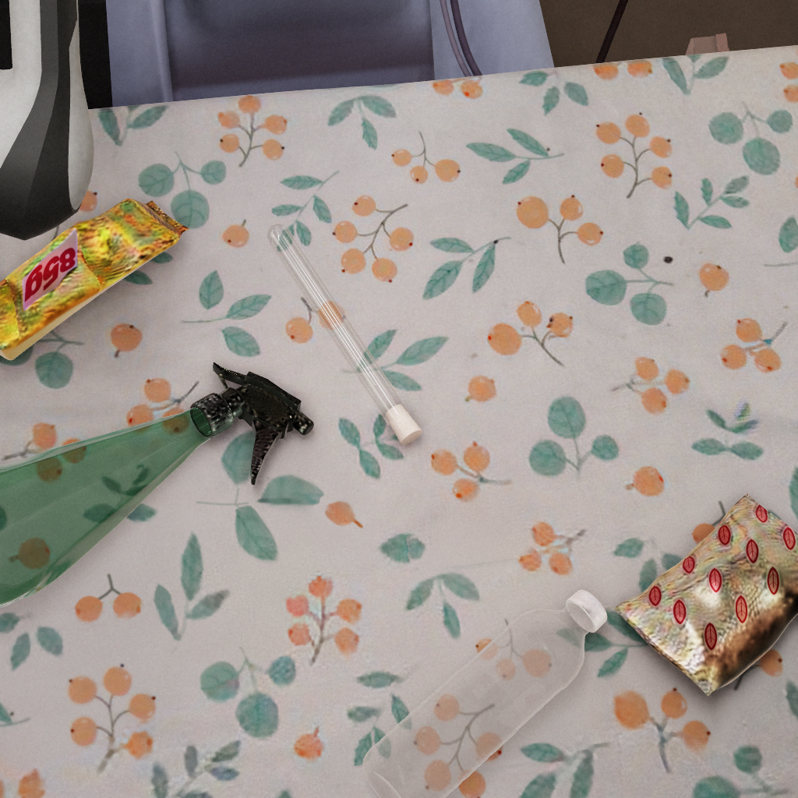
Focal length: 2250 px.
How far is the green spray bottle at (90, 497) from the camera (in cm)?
167.6
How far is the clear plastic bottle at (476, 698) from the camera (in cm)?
162.2
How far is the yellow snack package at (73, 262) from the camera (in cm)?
181.2
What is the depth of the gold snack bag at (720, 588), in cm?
169.2
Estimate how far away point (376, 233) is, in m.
1.854
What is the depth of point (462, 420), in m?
1.786
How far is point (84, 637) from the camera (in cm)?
168.7
